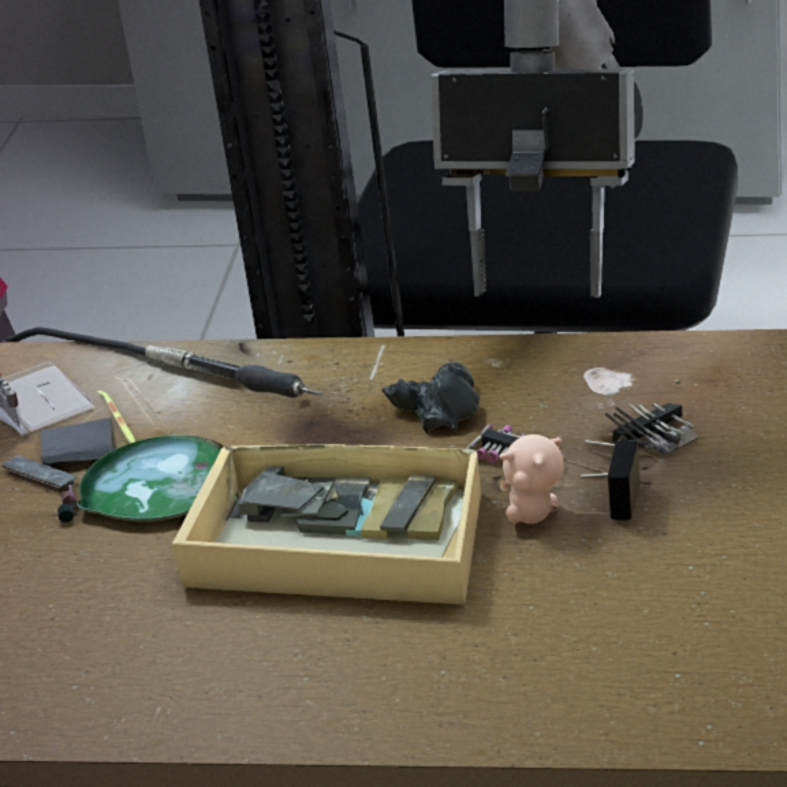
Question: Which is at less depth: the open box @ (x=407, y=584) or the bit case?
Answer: the open box

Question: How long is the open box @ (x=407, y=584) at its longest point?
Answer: 0.23 m

